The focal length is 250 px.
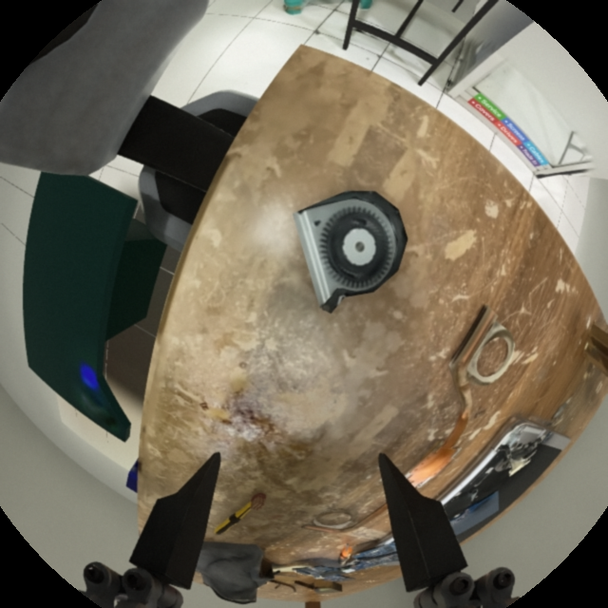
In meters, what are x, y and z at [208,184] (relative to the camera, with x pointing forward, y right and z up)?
(0.438, -0.190, 0.238)

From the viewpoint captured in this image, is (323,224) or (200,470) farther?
(323,224)

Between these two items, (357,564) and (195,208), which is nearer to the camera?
(357,564)

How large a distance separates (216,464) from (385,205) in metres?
0.142

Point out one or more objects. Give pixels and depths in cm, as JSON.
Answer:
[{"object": "blue laptop motherboard", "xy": [389, 552], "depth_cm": 20.9}, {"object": "black laptop chassis", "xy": [508, 481], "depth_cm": 18.2}, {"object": "laptop blower fan", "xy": [351, 229], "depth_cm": 11.8}, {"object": "gray cloth", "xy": [226, 576], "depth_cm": 19.4}, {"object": "copper heat pipe heatsink", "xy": [423, 474], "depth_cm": 17.1}]

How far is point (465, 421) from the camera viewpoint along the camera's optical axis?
15.5 centimetres

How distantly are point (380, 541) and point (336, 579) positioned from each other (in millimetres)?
192

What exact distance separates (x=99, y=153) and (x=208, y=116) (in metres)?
0.560

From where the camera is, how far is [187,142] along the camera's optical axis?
37.0cm

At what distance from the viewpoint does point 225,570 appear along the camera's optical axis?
19.9 cm

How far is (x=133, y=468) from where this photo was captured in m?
0.590

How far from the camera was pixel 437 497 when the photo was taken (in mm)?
187

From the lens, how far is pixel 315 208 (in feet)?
0.378

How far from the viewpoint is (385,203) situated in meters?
0.116

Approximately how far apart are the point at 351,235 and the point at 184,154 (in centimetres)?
43.9

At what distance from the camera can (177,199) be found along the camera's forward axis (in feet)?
1.813

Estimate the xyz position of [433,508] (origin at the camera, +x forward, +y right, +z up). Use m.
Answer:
(0.053, 0.040, -0.064)

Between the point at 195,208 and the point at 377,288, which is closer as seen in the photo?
the point at 377,288
